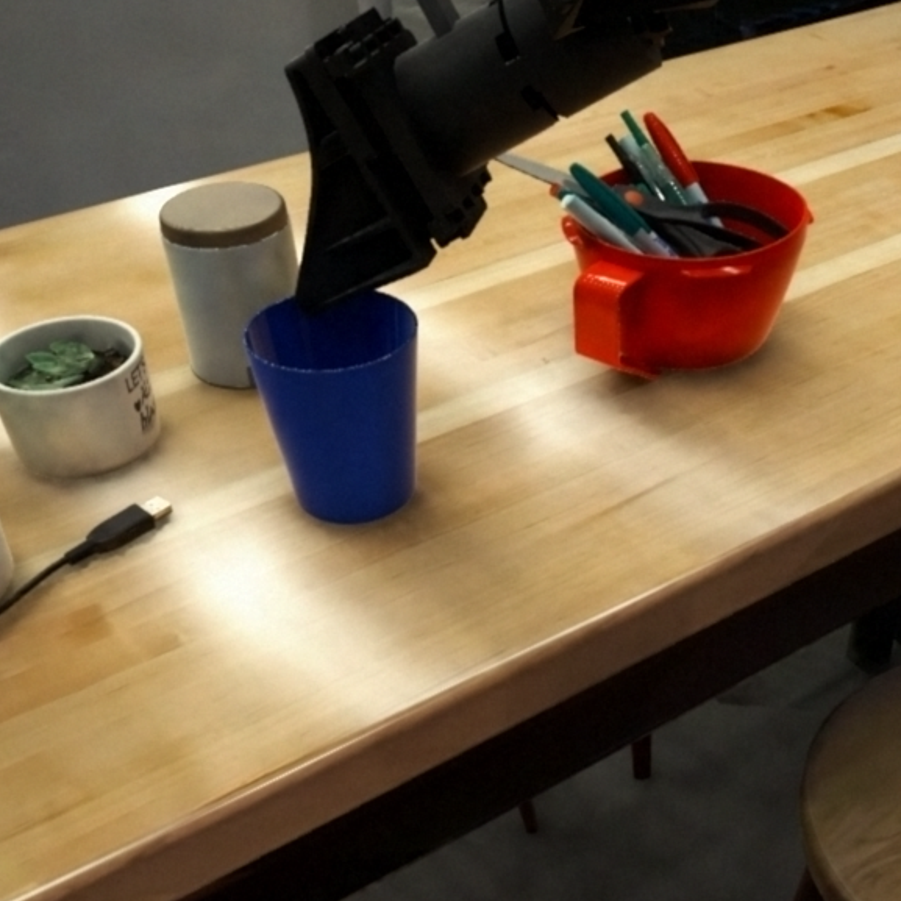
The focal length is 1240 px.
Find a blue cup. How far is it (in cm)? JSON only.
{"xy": [345, 405], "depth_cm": 57.1}
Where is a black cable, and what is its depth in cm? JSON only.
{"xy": [130, 516], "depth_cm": 61.9}
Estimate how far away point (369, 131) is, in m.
0.54
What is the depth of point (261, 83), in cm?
178.7
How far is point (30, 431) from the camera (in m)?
0.64
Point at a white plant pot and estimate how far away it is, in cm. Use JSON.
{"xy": [81, 373], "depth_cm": 66.9}
